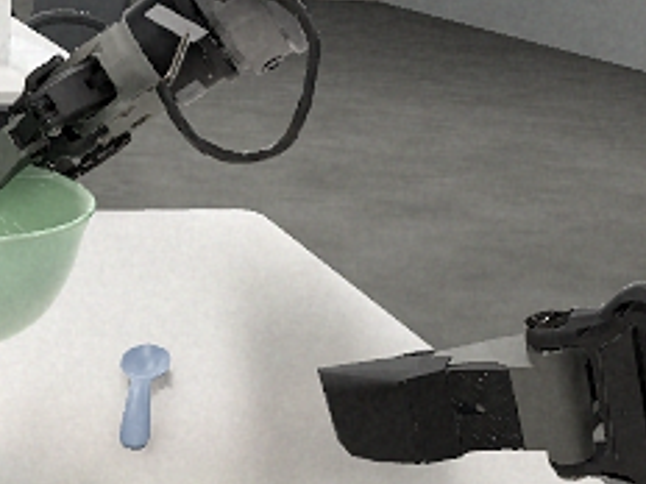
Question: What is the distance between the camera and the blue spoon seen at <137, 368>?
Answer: About 91.2 centimeters.

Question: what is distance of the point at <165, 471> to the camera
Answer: About 76.4 centimeters.

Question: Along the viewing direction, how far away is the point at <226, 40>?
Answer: About 61.4 centimeters.

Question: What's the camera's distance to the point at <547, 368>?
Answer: About 26.8 centimeters.

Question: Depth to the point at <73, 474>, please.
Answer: About 74.4 centimeters.

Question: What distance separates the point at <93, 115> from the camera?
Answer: About 62.1 centimeters.

